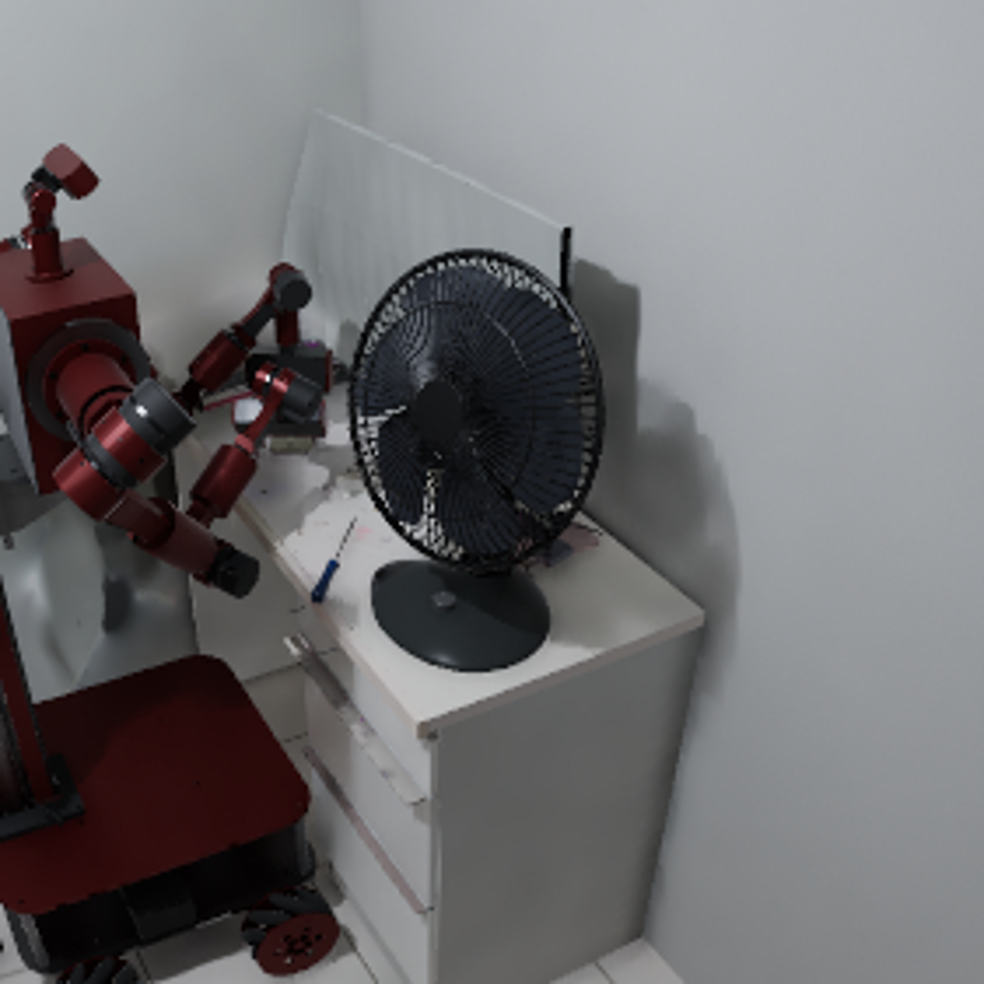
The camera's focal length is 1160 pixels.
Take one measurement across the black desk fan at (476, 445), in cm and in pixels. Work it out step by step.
Actual size ≈ 58.2 cm
Opposite edges: (476, 248), (476, 672)
Apparent size = 672 - 248 = 424 px
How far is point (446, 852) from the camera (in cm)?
169.6
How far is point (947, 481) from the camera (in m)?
1.241
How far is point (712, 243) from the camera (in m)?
1.493
